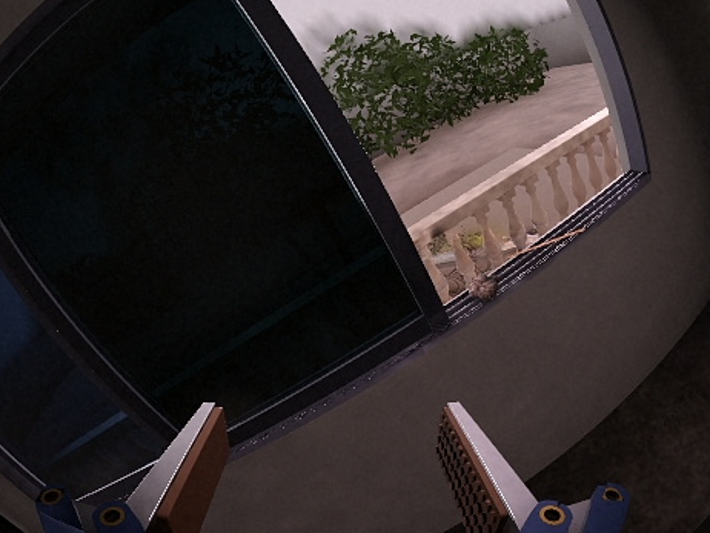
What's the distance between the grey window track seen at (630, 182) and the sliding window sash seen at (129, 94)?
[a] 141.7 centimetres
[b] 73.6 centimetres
a
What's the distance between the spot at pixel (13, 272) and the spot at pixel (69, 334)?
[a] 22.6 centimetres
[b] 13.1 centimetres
a
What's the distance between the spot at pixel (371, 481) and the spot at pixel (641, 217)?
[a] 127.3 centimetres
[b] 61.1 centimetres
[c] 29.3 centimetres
a
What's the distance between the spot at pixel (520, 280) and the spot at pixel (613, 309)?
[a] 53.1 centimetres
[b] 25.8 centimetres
a
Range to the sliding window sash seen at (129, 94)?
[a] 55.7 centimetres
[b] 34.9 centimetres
a
